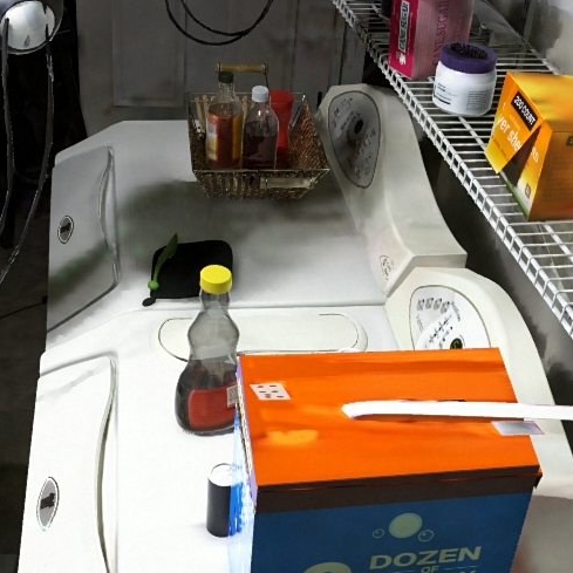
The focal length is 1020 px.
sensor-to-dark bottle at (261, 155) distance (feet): 6.3
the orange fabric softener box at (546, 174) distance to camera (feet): 4.2
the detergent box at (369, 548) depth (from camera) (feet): 3.4
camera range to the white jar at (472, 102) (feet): 5.1
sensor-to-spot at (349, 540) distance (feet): 3.3
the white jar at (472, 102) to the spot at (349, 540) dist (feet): 2.6
